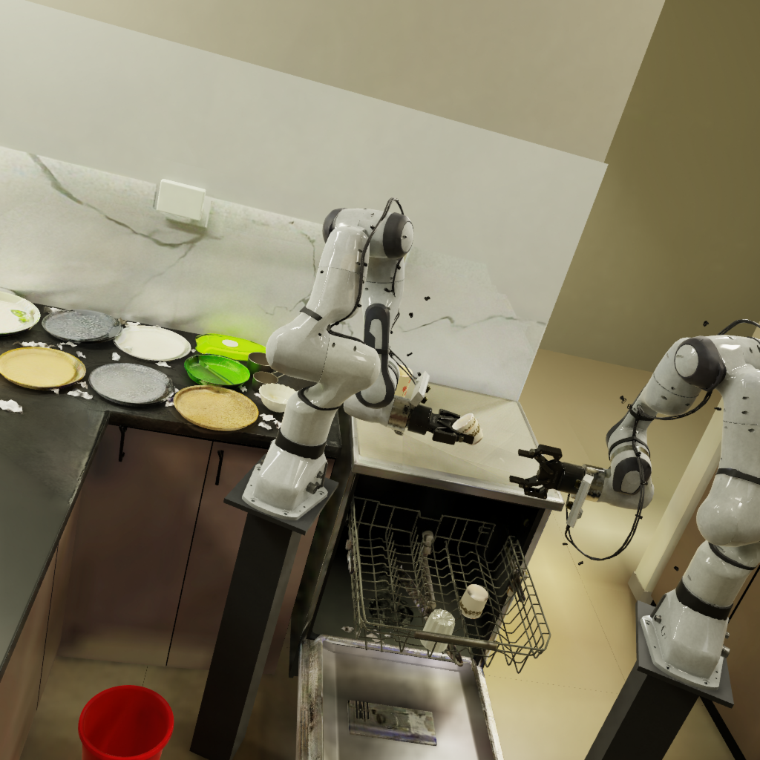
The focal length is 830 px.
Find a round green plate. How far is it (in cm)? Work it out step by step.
Location: (228, 370)
Edges: (184, 366), (249, 375)
Apparent size = sqrt((249 - 184)^2 + (375 - 366)^2) = 66 px
Actual size: about 18.7 cm
Distance = focal length * actual size / apparent size = 830 * 18.7 / 66 = 235.2 cm
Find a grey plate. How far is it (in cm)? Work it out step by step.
Location: (141, 387)
Edges: (89, 380), (175, 389)
Apparent size = sqrt((175 - 89)^2 + (389 - 380)^2) = 86 px
Actual size: about 21.9 cm
Distance = focal length * actual size / apparent size = 830 * 21.9 / 86 = 211.4 cm
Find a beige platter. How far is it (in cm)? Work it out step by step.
Location: (214, 414)
Edges: (173, 399), (257, 416)
Apparent size = sqrt((257 - 173)^2 + (416 - 399)^2) = 86 px
Actual size: about 22.2 cm
Distance = focal length * actual size / apparent size = 830 * 22.2 / 86 = 214.3 cm
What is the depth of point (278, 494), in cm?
185.1
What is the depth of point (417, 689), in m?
2.42
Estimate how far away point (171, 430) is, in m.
2.12
